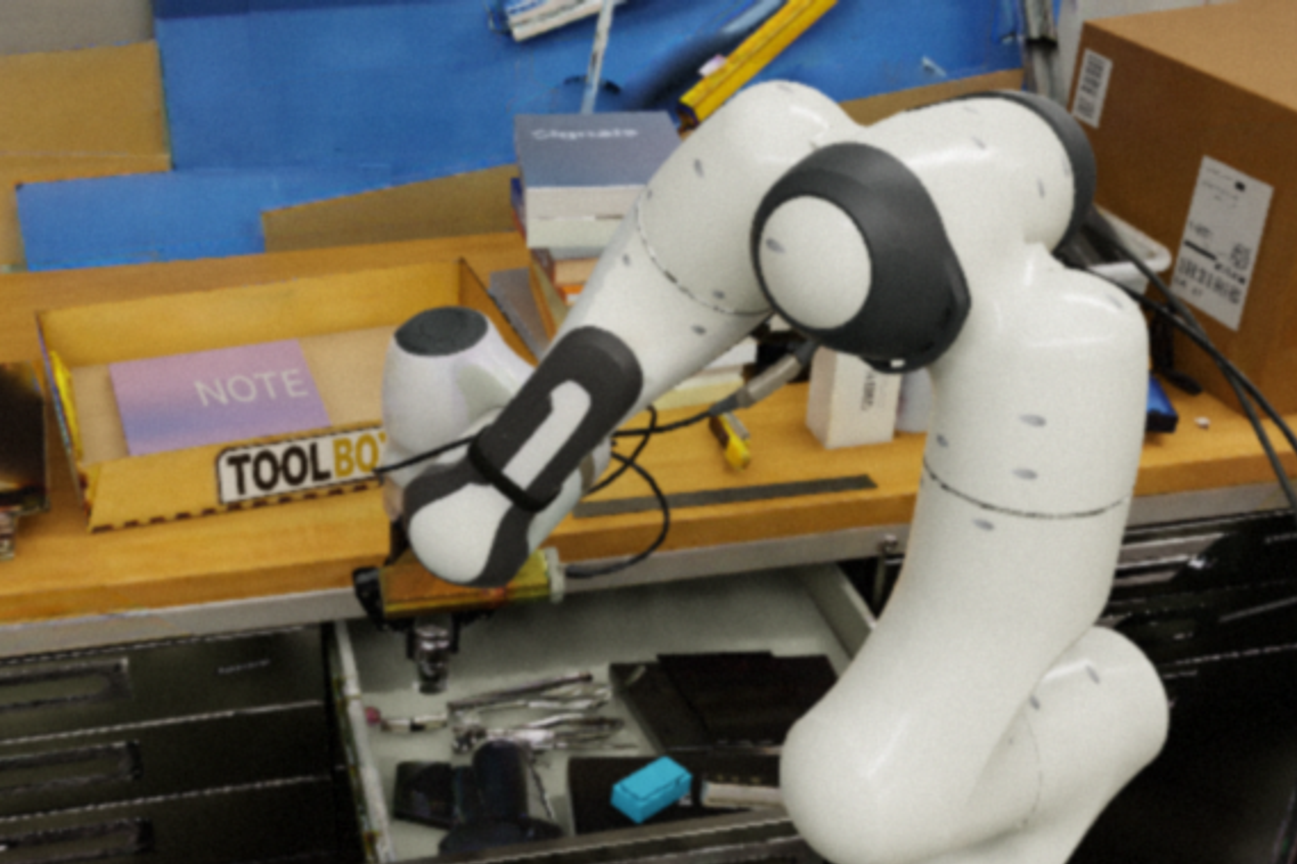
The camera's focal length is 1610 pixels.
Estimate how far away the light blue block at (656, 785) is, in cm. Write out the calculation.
Physical size: about 6.9 cm
Edge pixels: (618, 809), (685, 768)
Size in pixels = sqrt((685 - 618)^2 + (809 - 768)^2) = 79 px
Distance from the camera = focal length * physical size / size in pixels = 1610 * 6.9 / 79 = 140.6 cm
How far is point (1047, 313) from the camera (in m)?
0.805
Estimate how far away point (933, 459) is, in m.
0.872
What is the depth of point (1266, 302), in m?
1.610
